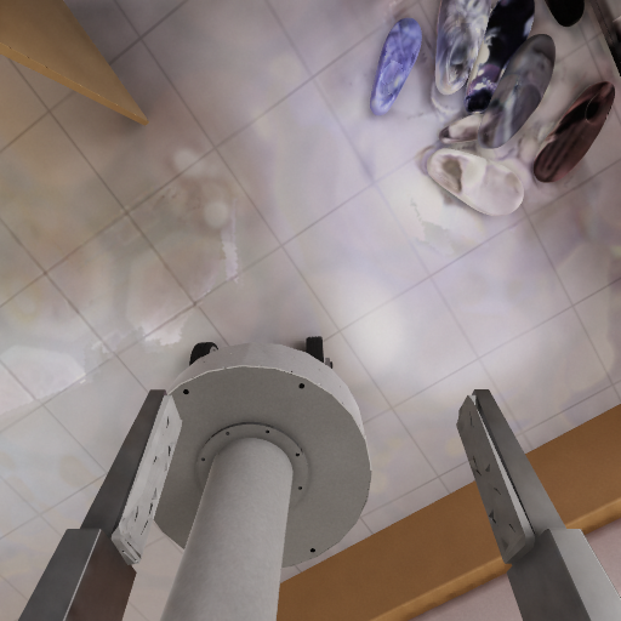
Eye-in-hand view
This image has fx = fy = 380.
Q: So how far away from us is the grey slipper located at (x=524, y=68) in this picture (millimeters)? Tell me briefly.
A: Estimated at 876 mm.
Q: How far away does the spot at (x=550, y=212) sit from the point where this was shot (millimeters)? Tell me briefly.
A: The spot at (x=550, y=212) sits about 1042 mm away.
Q: Checking: how far is the spot at (x=619, y=261) from the grey slipper located at (x=524, y=68) (millimeters)? Tell me briefly.
A: I get 596 mm.
Q: What distance is the mottled grey shoe located at (x=462, y=53) from the camera at (millimeters)? Tell me briefly.
A: Roughly 883 mm from the viewpoint.
Q: Tell me the distance from the viewpoint to the spot at (x=237, y=95). Report lengths in millimeters. Tell me briefly.
A: Depth: 968 mm.
Q: How far from the camera would you say the dark reddish-brown shoe located at (x=575, y=131) is (millimeters)? Tell me briefly.
A: Roughly 929 mm from the viewpoint.
Q: Depth-wise, the spot at (x=586, y=471) or the blue-purple shoe located at (x=393, y=58): which comes first? Tell me briefly.
A: It's the blue-purple shoe located at (x=393, y=58).
Q: The spot at (x=6, y=366) — depth (millimeters)? Tell me briefly.
A: Close to 1161 mm.
